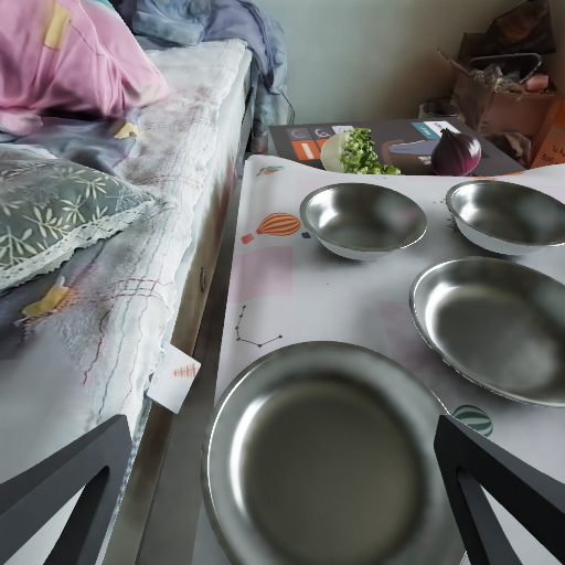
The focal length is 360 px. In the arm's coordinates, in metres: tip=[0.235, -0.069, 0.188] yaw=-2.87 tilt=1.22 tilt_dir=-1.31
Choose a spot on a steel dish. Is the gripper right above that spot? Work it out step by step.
Steel dish: at (500, 316)
Spot straight below the gripper: (279, 549)
Error right in the picture ≈ 0.239 m
Error up in the picture ≈ 0.207 m
Picture right, in the arm's axes = (cos(yaw), sin(yaw)) = (cos(-2.87), sin(-2.87)) = (-0.963, -0.268)
Picture up, in the arm's axes = (-sin(yaw), cos(yaw)) = (0.268, -0.963)
Move = error right × picture right + error up × picture up = 0.239 × (-0.963, -0.268) + 0.207 × (0.268, -0.963) = (-0.175, -0.263) m
New position = tip + move = (0.235, -0.069) + (-0.175, -0.263) = (0.060, -0.332) m
Distance to move = √((-0.175)² + (-0.263)²) = 0.316 m
Lined up (within 0.02 m)? 0.316 ≥ 0.02, so no
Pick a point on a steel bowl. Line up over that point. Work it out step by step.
Steel bowl: at (369, 232)
Spot straight below the gripper: (279, 549)
Error right in the picture ≈ 0.124 m
Error up in the picture ≈ 0.362 m
Picture right, in the arm's axes = (cos(yaw), sin(yaw)) = (cos(-2.87), sin(-2.87)) = (-0.963, -0.268)
Picture up, in the arm's axes = (-sin(yaw), cos(yaw)) = (0.268, -0.963)
Move = error right × picture right + error up × picture up = 0.124 × (-0.963, -0.268) + 0.362 × (0.268, -0.963) = (-0.022, -0.382) m
New position = tip + move = (0.235, -0.069) + (-0.022, -0.382) = (0.213, -0.451) m
Distance to move = √((-0.022)² + (-0.382)²) = 0.383 m
Lined up before moving (within 0.02 m)? 0.383 ≥ 0.02, so no
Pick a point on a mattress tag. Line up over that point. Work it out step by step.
Mattress tag: at (169, 374)
Spot straight below the gripper: (279, 549)
Error right in the picture ≈ -0.099 m
Error up in the picture ≈ 0.125 m
Picture right, in the arm's axes = (cos(yaw), sin(yaw)) = (cos(-2.87), sin(-2.87)) = (-0.963, -0.268)
Picture up, in the arm's axes = (-sin(yaw), cos(yaw)) = (0.268, -0.963)
Move = error right × picture right + error up × picture up = -0.099 × (-0.963, -0.268) + 0.125 × (0.268, -0.963) = (0.129, -0.094) m
New position = tip + move = (0.235, -0.069) + (0.129, -0.094) = (0.364, -0.163) m
Distance to move = √(0.129² + (-0.094)²) = 0.160 m
Lined up before moving (within 0.02 m)? 0.160 ≥ 0.02, so no
